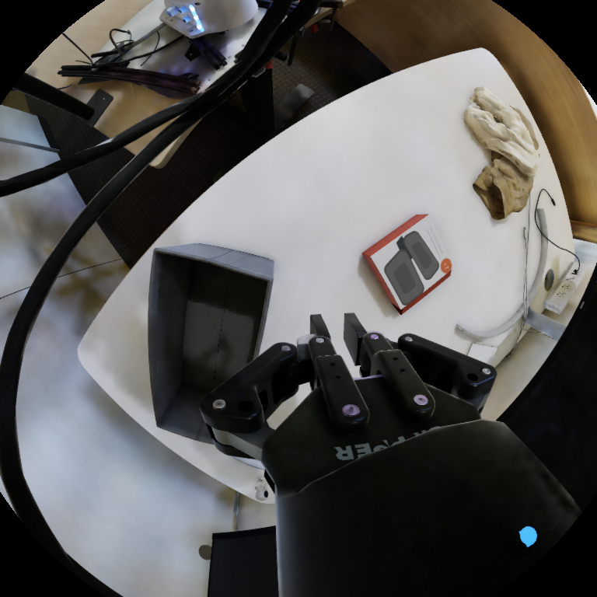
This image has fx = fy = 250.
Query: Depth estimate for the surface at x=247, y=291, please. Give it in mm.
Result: 393 mm
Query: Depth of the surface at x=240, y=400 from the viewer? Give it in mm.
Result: 82 mm
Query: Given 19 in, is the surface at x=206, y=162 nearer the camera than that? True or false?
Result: false
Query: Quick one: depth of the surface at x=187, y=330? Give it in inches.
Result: 15.9 in
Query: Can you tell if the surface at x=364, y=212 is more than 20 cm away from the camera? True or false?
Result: true
